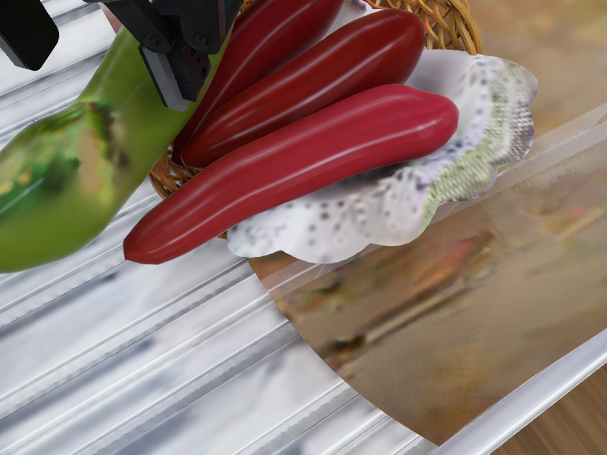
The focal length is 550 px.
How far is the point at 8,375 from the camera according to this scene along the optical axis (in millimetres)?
272

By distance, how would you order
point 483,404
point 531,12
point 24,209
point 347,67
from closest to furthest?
point 483,404
point 24,209
point 347,67
point 531,12

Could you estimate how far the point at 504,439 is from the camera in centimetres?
25.0

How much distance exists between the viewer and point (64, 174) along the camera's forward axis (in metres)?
0.203

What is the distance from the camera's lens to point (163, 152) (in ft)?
0.840

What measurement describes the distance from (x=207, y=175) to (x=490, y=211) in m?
0.142

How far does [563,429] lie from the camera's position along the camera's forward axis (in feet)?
3.068

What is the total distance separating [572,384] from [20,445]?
0.255 metres

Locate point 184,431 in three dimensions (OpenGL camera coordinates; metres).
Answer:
(-0.053, -0.092, -0.258)

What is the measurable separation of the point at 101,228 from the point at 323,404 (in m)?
0.132

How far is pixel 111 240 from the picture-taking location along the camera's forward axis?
0.295 metres

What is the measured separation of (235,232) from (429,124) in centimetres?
9.9

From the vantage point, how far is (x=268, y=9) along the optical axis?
29.1 cm

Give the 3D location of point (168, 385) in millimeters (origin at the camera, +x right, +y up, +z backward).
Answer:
(-62, -73, -266)

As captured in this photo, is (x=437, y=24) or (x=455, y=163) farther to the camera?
(x=437, y=24)

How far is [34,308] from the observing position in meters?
0.296

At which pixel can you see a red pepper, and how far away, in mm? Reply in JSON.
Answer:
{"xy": [217, 191], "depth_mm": 234}

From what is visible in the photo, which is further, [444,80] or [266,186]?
[444,80]
